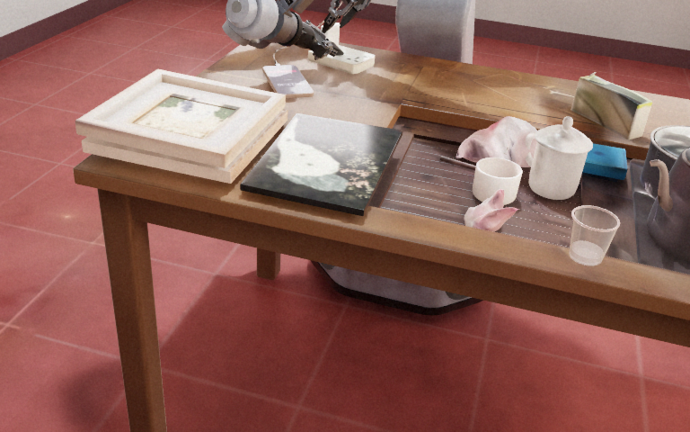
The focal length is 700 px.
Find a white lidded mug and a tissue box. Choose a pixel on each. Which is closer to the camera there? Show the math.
White lidded mug: at (554, 168), depth ≈ 117.2 cm
Tissue box: at (628, 116), depth ≈ 133.5 cm
Comparison: 117.2 < 133.5
Closer to the camera: white lidded mug
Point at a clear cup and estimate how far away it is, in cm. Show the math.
Pixel: (589, 220)
Edges: (592, 265), (596, 206)
Apparent size = √((596 - 592)² + (265 - 206)²) = 59 px
Real size ≈ 8.3 cm
Distance from the camera = focal length · real size / apparent size = 700 · 8.3 / 59 = 98.5 cm
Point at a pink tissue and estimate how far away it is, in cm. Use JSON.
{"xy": [495, 211], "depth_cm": 106.2}
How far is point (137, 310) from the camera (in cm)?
126.5
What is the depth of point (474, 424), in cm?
164.5
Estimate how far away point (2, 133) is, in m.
2.71
